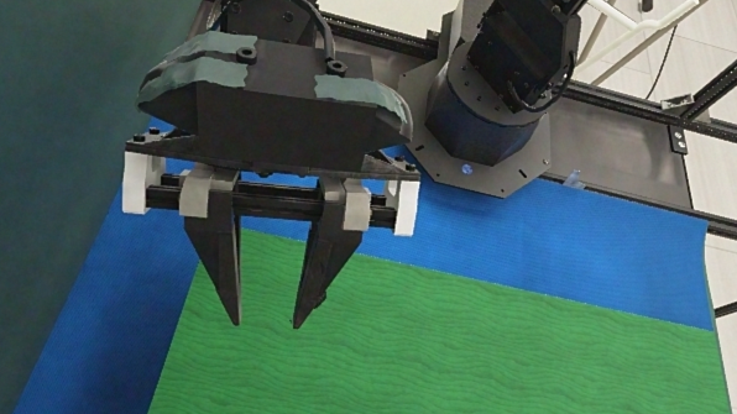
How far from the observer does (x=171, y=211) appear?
1.731ft

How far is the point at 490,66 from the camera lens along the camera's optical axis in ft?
1.756

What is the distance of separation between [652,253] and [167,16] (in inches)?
25.88

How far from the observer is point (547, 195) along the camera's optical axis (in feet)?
2.049

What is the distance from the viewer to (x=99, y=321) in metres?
0.465

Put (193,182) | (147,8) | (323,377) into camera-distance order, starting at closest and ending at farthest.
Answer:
(193,182) < (323,377) < (147,8)

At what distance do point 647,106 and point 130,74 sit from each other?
69.0cm

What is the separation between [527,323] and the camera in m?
0.449

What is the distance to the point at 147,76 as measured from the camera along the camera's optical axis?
15.8 cm

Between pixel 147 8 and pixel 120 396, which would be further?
pixel 147 8

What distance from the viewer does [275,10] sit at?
0.228 metres

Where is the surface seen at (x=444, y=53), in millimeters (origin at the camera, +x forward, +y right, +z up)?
(665, 102, 205)

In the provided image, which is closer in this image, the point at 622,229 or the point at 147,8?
the point at 147,8

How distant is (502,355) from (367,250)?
0.188 m

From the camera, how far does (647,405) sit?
0.437 meters

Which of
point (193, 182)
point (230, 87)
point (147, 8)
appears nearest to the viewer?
point (230, 87)

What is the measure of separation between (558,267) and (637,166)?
0.737 ft

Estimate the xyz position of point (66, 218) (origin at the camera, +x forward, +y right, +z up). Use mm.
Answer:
(449, -275, -10)

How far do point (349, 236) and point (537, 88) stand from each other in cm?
32.7

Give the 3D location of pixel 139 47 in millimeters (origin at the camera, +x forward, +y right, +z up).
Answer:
(526, -244, 170)

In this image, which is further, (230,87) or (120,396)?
(120,396)

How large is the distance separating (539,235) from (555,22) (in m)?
0.255

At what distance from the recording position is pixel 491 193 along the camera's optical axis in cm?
57.6
